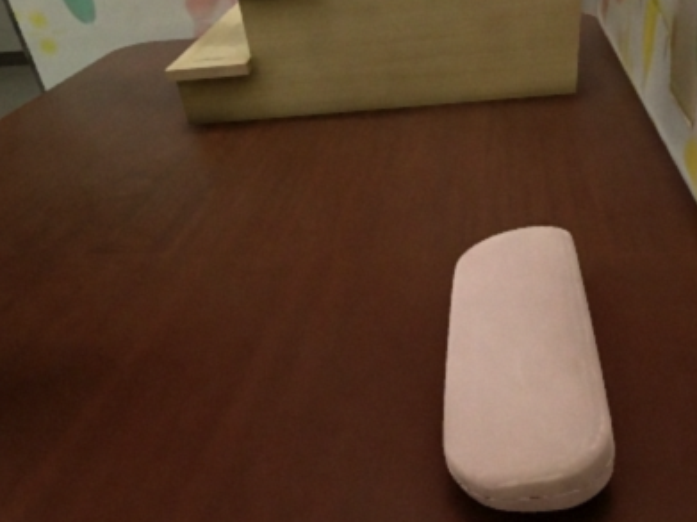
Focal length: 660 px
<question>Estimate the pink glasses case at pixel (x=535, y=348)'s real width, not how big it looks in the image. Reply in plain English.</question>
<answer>Probably around 56 millimetres.</answer>
